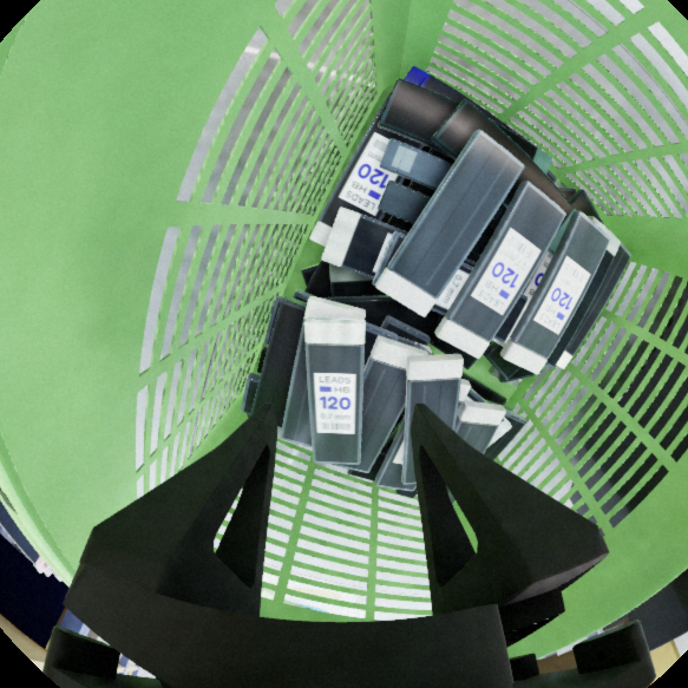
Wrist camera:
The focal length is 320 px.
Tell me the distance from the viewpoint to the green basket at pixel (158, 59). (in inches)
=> 1.2
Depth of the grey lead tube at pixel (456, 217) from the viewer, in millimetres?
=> 142
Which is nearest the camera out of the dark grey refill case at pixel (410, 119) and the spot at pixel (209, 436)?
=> dark grey refill case at pixel (410, 119)
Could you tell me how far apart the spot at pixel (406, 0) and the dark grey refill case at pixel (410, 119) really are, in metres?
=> 0.067
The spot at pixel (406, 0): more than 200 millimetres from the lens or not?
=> no
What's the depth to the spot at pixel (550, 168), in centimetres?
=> 17.1
